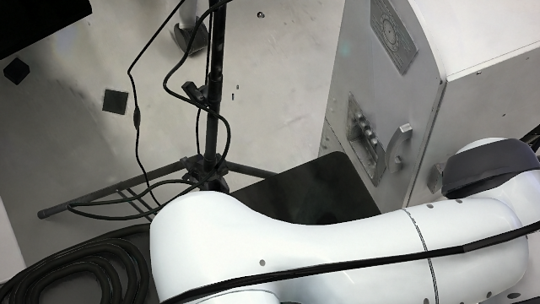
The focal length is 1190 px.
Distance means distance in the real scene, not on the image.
The estimated distance from the spot at pixel column 416, row 288 to the spot at pixel column 5, row 39 is 1.20 m.
The estimated distance from the spot at pixel column 34, row 19 to the spot at pixel column 451, row 293 is 1.22 m.
The estimated distance from the spot at pixel column 141, row 266 to the spot at pixel column 386, row 183 is 0.53 m.
Measured from the camera, the closer of the spot at pixel column 5, row 39 and the spot at pixel column 451, row 293 is the spot at pixel column 451, row 293.
